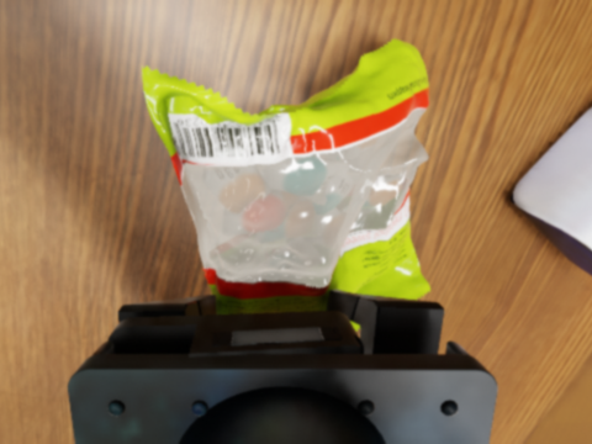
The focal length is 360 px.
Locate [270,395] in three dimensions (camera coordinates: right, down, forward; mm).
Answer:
(-6, 39, 81)

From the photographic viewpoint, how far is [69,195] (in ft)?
0.567

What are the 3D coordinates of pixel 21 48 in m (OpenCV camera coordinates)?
(-0.116, -0.073, 0.142)

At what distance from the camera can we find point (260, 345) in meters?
0.090

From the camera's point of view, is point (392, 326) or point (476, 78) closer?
point (392, 326)

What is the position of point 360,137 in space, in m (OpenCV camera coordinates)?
(0.022, -0.029, 0.126)

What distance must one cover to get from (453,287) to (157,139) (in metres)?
0.243

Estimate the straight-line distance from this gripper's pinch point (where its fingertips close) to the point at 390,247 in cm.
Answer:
7.0

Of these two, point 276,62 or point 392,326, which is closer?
point 392,326

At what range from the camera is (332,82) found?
19.1 cm

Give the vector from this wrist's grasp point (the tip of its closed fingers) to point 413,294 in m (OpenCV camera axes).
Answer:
(0.087, 0.003, 0.048)

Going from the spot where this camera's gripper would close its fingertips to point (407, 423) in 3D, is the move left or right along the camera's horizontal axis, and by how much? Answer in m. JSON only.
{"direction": "right", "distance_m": 0.040}

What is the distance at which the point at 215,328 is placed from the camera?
0.098m

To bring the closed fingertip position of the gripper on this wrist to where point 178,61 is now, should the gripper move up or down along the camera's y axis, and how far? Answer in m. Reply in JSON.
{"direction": "up", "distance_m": 0.118}

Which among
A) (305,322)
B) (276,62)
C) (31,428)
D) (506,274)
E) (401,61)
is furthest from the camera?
(506,274)

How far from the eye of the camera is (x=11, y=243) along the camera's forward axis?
0.570 feet

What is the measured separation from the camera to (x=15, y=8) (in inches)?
5.36

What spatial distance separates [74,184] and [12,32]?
0.068m

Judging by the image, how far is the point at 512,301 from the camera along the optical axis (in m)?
0.321

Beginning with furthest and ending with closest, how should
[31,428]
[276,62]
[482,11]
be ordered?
[31,428]
[482,11]
[276,62]

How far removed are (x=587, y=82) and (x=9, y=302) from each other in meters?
0.372

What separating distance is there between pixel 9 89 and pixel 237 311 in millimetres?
142

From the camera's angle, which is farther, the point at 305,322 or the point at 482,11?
the point at 482,11

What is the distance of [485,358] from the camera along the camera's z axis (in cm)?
34.8

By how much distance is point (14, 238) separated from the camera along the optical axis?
0.173 m

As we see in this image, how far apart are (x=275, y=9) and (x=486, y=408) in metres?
0.173

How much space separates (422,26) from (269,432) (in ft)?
0.661
